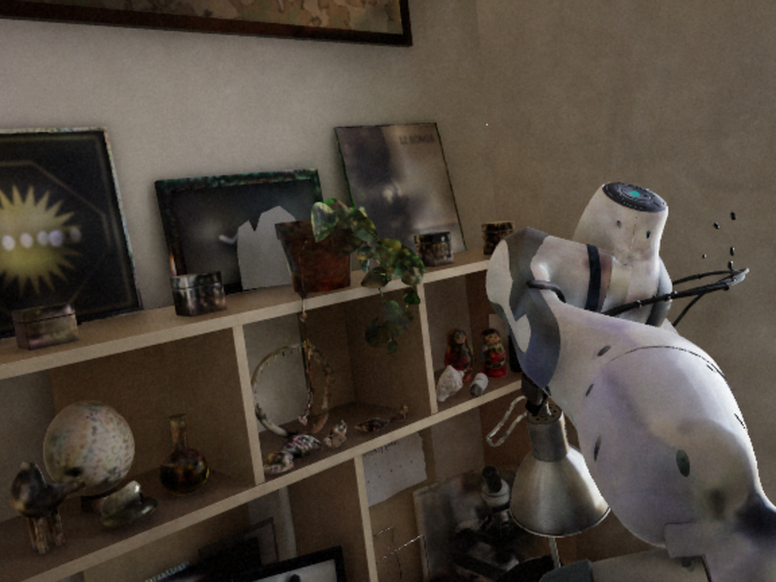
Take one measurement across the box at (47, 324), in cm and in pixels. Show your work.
Real size ≈ 5.5 cm
Opposite edges: (44, 306), (51, 346)
Apparent size = √((51 - 44)² + (346 - 306)²) = 41 px
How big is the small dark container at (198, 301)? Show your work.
Real size ≈ 7.6 cm
Opposite edges: (173, 298), (223, 289)
Apparent size = √((223 - 173)² + (298 - 289)²) = 51 px
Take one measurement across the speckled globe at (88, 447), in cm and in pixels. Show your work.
Real size ≈ 14.0 cm
Opposite edges: (88, 400), (88, 495)
Apparent size = 495 - 400 = 95 px
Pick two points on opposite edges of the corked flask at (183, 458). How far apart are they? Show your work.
Real size ≈ 12.5 cm
Opposite edges: (183, 413), (183, 495)
Apparent size = 495 - 413 = 82 px
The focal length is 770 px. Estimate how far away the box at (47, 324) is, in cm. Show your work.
Distance = focal length × real size / apparent size = 770 × 5.5 / 41 = 103.3 cm
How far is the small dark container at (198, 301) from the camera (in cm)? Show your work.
Distance = focal length × real size / apparent size = 770 × 7.6 / 51 = 114.7 cm
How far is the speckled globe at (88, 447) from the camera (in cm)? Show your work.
Distance = focal length × real size / apparent size = 770 × 14.0 / 95 = 113.5 cm
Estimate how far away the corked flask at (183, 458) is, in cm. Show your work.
Distance = focal length × real size / apparent size = 770 × 12.5 / 82 = 117.4 cm
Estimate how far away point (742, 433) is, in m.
0.47
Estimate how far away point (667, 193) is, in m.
1.69
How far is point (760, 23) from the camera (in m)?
1.49
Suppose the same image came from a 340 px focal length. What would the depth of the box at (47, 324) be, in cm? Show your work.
Distance = focal length × real size / apparent size = 340 × 5.5 / 41 = 45.6 cm
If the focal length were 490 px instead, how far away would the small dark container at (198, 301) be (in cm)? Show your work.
Distance = focal length × real size / apparent size = 490 × 7.6 / 51 = 73.0 cm
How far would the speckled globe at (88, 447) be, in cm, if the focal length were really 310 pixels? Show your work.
Distance = focal length × real size / apparent size = 310 × 14.0 / 95 = 45.7 cm
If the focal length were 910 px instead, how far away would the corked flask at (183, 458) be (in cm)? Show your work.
Distance = focal length × real size / apparent size = 910 × 12.5 / 82 = 138.7 cm
